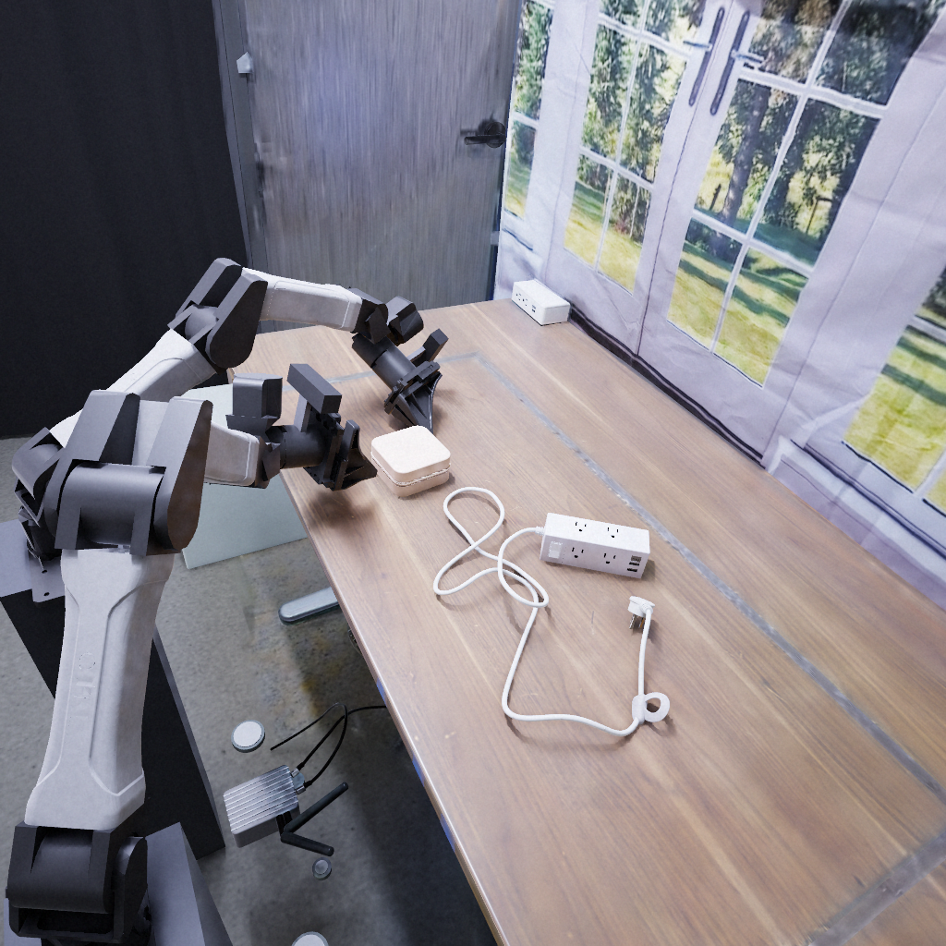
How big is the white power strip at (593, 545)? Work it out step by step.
Actual size ≈ 14.3 cm
Endpoints: (542, 536), (649, 555)
Apparent size = √((649 − 542)² + (555 − 536)²) = 109 px
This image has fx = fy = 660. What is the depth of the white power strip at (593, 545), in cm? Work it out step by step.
Distance from the camera = focal length × actual size ÷ apparent size = 660 × 14.3 ÷ 109 = 86.6 cm
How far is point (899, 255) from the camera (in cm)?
83.8
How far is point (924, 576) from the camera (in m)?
0.921
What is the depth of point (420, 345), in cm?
136.5
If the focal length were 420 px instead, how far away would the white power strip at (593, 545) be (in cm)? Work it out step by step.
Distance from the camera = focal length × actual size ÷ apparent size = 420 × 14.3 ÷ 109 = 55.1 cm
